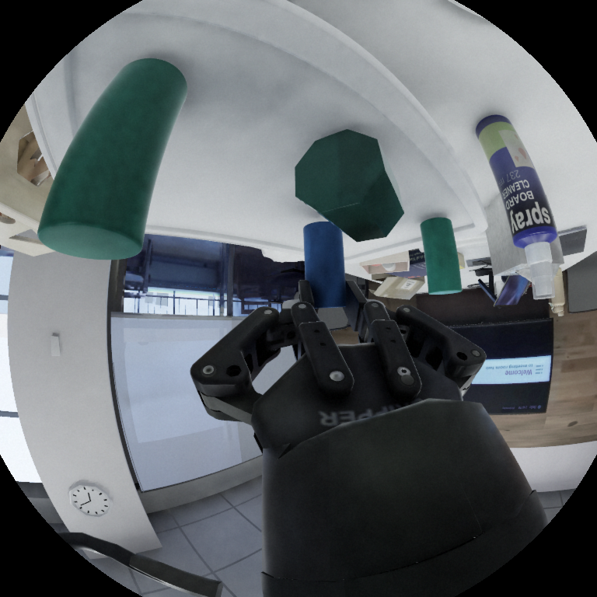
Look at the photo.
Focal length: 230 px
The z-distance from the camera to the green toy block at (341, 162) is 0.078m.
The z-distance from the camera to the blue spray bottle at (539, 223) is 0.110m.
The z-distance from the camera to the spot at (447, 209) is 0.148m.
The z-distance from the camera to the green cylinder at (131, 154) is 0.035m.
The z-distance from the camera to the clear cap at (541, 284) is 0.120m.
